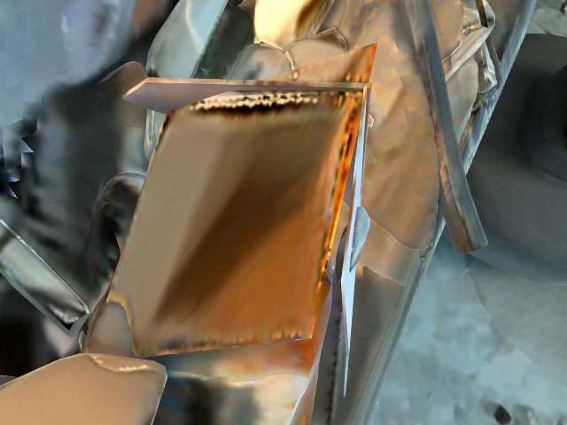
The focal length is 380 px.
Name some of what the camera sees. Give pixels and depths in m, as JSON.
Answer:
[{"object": "small brown carton", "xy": [214, 232], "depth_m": 0.161}, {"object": "long thin strip", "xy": [469, 230], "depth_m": 0.227}]

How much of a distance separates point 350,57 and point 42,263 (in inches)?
7.19

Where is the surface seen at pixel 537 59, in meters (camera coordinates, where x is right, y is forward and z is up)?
(0.576, 0.873, 0.347)

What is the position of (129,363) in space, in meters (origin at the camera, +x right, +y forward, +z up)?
(-0.064, 0.161, -0.063)

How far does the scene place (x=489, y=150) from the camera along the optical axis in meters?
0.81

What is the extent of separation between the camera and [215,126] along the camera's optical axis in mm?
156

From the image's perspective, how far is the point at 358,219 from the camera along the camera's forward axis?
17.0 centimetres

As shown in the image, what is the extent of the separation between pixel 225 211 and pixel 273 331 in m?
0.06

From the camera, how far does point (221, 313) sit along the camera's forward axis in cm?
16.5

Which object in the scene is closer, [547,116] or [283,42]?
[283,42]

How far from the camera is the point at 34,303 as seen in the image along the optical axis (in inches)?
7.57

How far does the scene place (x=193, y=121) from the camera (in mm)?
157

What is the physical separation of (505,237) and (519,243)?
0.094 ft

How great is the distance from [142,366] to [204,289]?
40 mm

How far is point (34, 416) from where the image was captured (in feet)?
0.43

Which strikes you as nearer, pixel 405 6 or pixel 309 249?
pixel 309 249

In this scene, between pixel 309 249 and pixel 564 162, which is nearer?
pixel 309 249

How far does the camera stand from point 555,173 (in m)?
0.78
